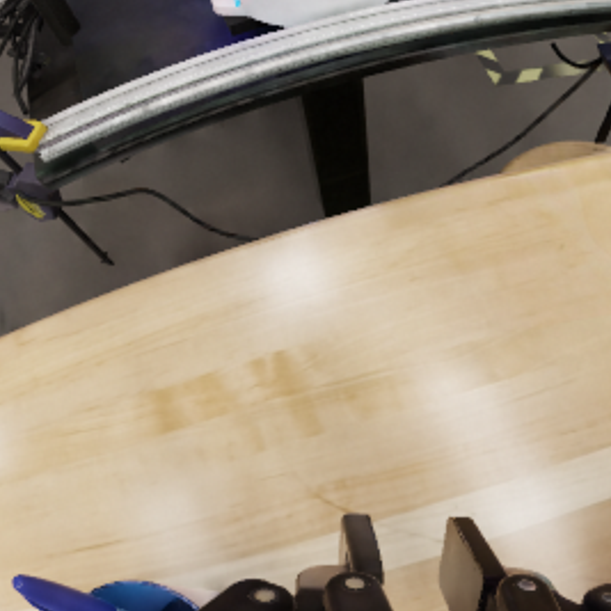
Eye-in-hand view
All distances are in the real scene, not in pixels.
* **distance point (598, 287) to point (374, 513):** 18.7 cm
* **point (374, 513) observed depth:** 29.7 cm
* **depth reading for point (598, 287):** 33.1 cm
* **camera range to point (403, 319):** 33.6 cm
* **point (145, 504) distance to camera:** 31.3 cm
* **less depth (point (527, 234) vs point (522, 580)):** point (522, 580)
